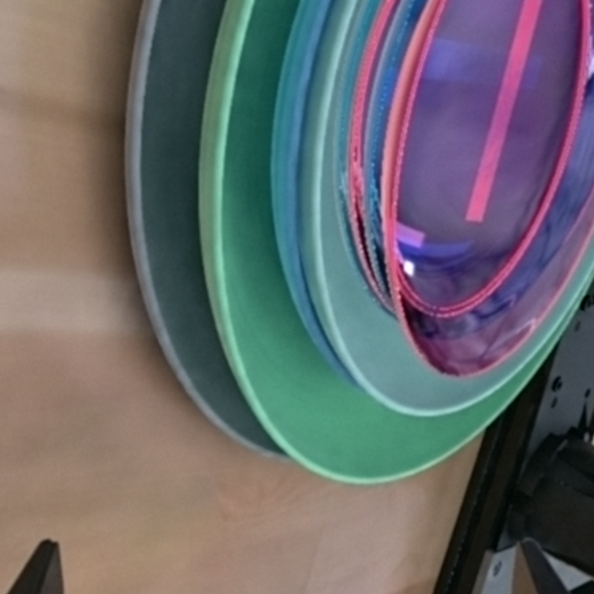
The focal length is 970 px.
Depth to the surface at x=336, y=516, please. I need it in inches. Leave out the unit.
16.1
How much distance separates the camera from the blue plate at pixel x=287, y=146 in inches? Leave out the unit.
9.7
Tell me how far into the scene the pink clear plate at pixel x=566, y=59 sits, measured from the camera. I need it in inches. Leave out the unit.
12.9
Camera distance of the surface at x=188, y=254 in inches? Leave out the unit.
11.2
